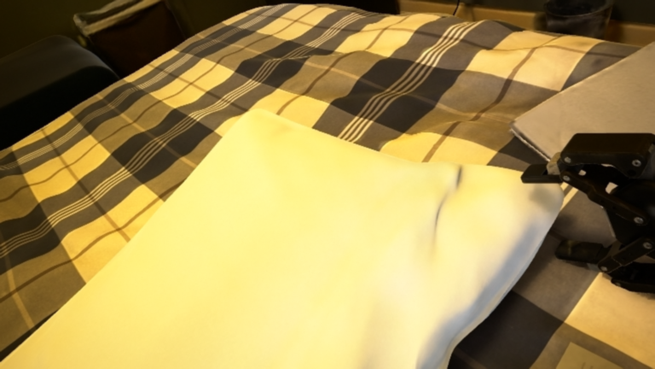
<question>Which is farther from the spot the photo was taken from, the spot at pixel 397,66 or the spot at pixel 532,240?</question>
<answer>spot at pixel 397,66</answer>
<question>What's the camera's distance to the spot at pixel 576,38? (Unit: cm) No need to be exact. Just the number.</question>
<answer>66</answer>
<question>Okay, the spot at pixel 579,272 versus the spot at pixel 535,71: which one's closer to the camera?</question>
<answer>spot at pixel 579,272</answer>
<question>Give me the range from the camera to the spot at pixel 187,325. (Unit: cm) No need to be exact. Just the number.</question>
<answer>40</answer>
<question>Range to the spot at pixel 430,78? (Unit: cm) No need to be exact. Just the number.</question>
<answer>72</answer>
<question>Distance from the spot at pixel 430,78 to the spot at pixel 397,66? (Unit: cm) No need to be exact. Just the number.</question>
<answer>7</answer>
